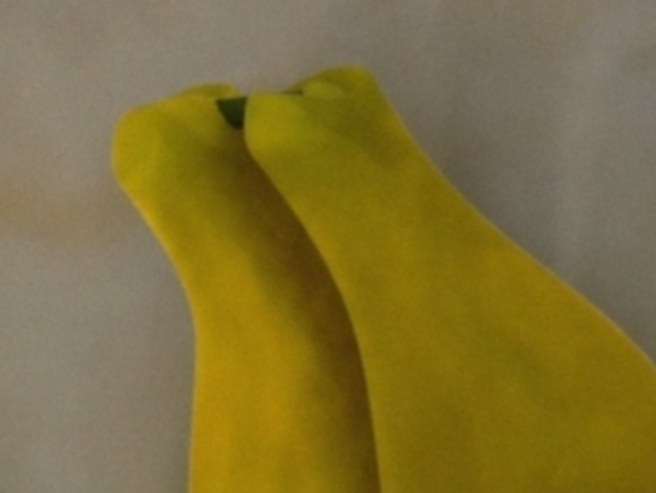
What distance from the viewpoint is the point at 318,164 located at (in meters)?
0.111

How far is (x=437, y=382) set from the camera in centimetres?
11.4

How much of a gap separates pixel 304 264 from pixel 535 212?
55mm

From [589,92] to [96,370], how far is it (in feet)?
0.262

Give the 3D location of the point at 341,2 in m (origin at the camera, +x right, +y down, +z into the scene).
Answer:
(0.002, -0.037, 0.188)

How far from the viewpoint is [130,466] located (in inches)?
6.91

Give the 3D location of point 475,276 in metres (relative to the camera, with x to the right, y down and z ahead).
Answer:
(0.013, 0.003, 0.115)

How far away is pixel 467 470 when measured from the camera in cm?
11.2

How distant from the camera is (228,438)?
13.1 cm

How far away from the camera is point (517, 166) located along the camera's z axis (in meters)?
0.175

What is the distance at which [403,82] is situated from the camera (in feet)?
0.599

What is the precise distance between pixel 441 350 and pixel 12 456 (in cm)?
8.9

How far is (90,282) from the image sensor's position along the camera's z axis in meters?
0.185

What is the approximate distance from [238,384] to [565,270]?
5.9 cm

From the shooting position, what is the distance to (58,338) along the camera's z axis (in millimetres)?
183

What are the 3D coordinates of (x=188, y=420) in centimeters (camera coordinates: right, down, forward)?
(-2.0, 2.4, 17.6)

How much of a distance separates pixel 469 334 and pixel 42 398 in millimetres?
88
